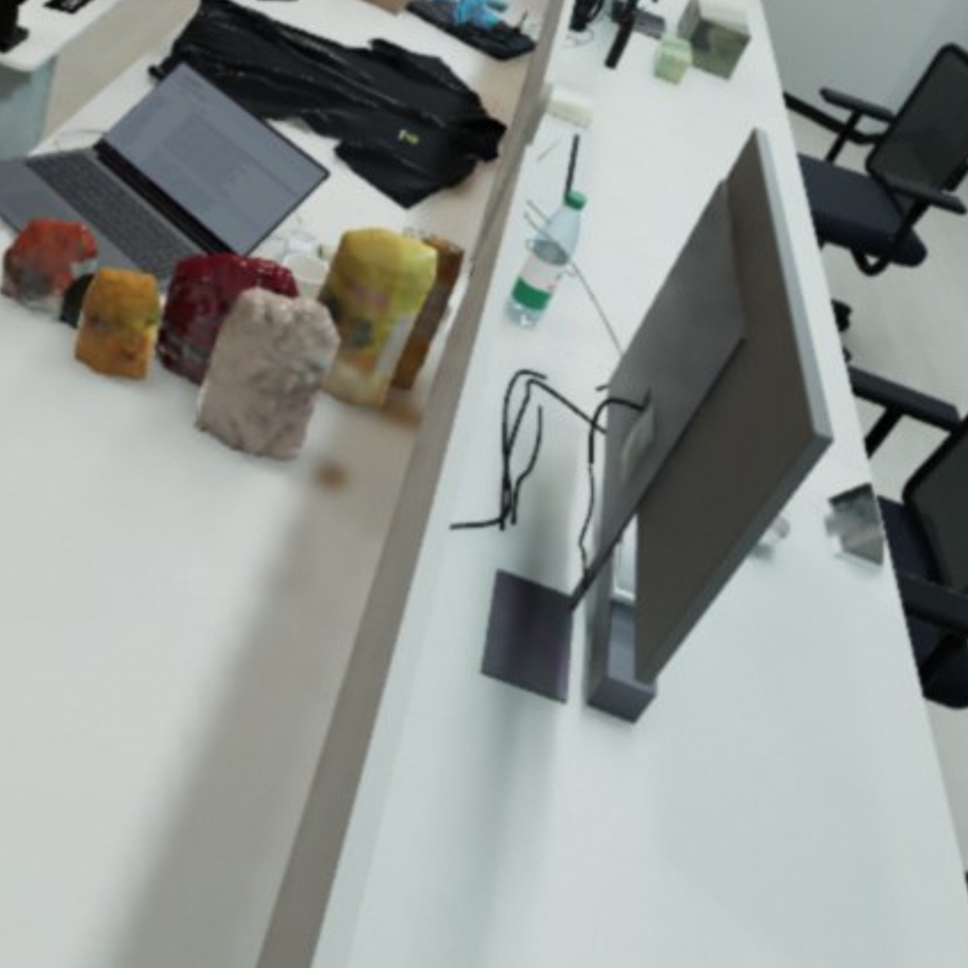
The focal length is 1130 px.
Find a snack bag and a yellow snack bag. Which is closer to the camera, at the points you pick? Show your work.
Snack bag: pixel (297, 350), depth ~ 128.8 cm
Yellow snack bag: pixel (380, 318), depth ~ 142.4 cm
Comparison: 128.8 < 142.4
Closer: snack bag
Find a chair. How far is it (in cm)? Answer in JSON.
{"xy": [966, 539], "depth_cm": 201.6}
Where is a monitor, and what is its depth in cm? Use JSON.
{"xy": [713, 329], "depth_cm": 119.2}
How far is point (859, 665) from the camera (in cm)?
144.6
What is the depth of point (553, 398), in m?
1.685
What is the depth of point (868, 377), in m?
2.204
